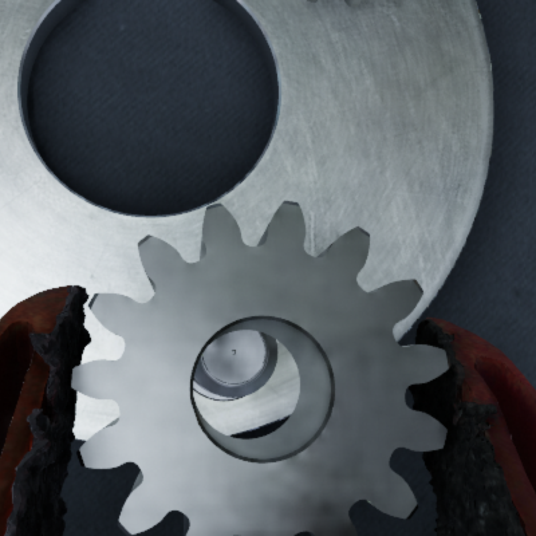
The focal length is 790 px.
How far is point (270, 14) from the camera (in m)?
0.16
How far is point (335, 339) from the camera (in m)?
0.09
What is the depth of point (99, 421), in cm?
14.5
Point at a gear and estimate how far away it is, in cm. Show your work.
Pixel: (339, 418)
Endpoints: (74, 368), (449, 368)
Size in pixels = 449 - 74 = 375 px
Actual size ~ 4.1 cm
Distance from the camera = focal length * actual size / size in pixels = 790 * 4.1 / 375 = 8.6 cm
